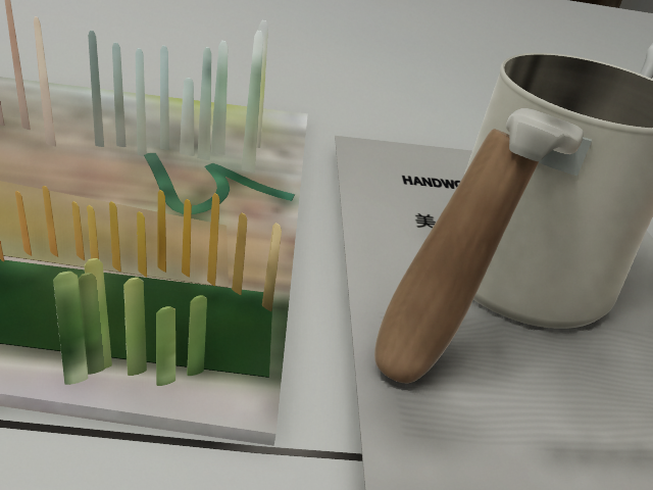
How far is the white gooseneck kettle near (517, 234) from where the picture was taken, in cm? Roughly is fine.

~23 centimetres

How far is the colourful board near (129, 294) from where the picture was taken, in cm? Roughly is fine.

~19 centimetres

How far is point (31, 385) from where the picture was taken, in cm? Roughly is fine.

~20 centimetres

